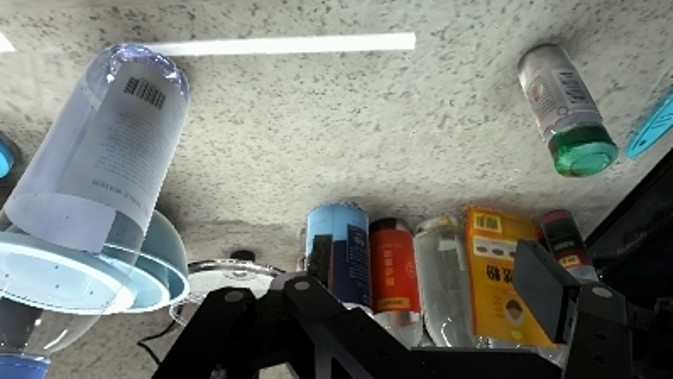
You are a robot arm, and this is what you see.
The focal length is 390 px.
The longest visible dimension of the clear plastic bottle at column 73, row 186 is 22.4 cm.
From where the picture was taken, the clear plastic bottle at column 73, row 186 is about 23.4 cm away.
